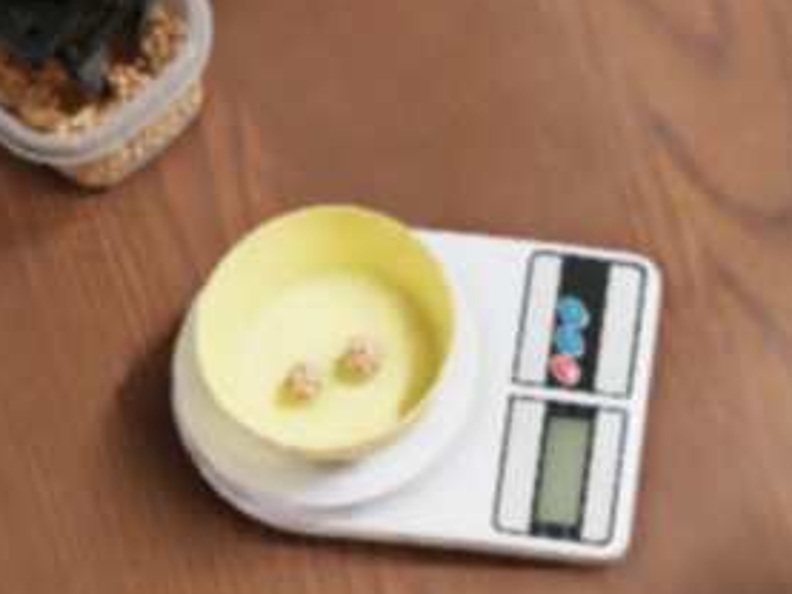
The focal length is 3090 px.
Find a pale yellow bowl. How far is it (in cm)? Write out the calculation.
Position in the image: (355, 264)
Opposite edges: (214, 272), (440, 385)
Size in pixels = √((440 − 214)² + (385 − 272)²) = 253 px
Physical size ≈ 11.5 cm
Depth = focal length × physical size / size in pixels = 3090 × 11.5 / 253 = 140.5 cm
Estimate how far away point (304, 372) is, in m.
1.42
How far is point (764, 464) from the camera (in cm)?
145.1
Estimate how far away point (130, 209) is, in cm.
151.2
